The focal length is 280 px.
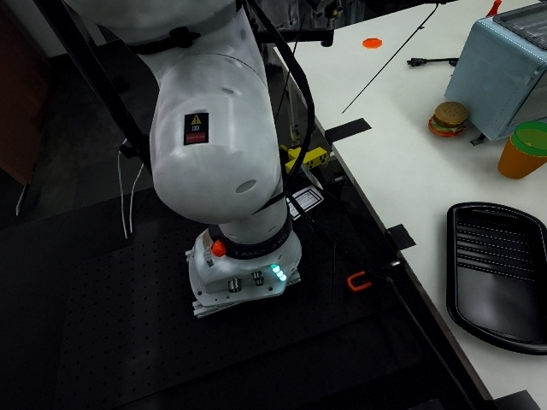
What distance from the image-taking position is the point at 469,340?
42.7 cm

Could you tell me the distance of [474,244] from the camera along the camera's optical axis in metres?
0.507

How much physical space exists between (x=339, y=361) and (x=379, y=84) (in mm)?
737

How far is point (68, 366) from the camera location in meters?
0.518

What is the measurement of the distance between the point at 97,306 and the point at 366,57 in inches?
40.10

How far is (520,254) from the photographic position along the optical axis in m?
0.486

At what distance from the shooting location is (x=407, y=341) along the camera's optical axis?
19.04 inches

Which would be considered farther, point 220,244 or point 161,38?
point 220,244

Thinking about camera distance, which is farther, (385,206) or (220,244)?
(385,206)

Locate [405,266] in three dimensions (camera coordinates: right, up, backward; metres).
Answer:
(0.247, -0.116, -0.522)

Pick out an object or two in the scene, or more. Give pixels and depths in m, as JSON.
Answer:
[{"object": "orange cup", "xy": [508, 168], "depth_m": 0.559}, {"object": "toy hamburger", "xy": [443, 121], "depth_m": 0.649}]

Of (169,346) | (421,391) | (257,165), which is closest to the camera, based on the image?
(257,165)

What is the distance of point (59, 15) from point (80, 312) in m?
0.533

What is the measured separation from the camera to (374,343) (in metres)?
0.488

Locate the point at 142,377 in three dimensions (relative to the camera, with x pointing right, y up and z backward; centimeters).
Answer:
(-23.2, -30.4, -49.2)

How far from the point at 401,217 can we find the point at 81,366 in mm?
672

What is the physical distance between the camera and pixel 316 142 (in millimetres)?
1809

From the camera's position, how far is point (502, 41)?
52.2 centimetres
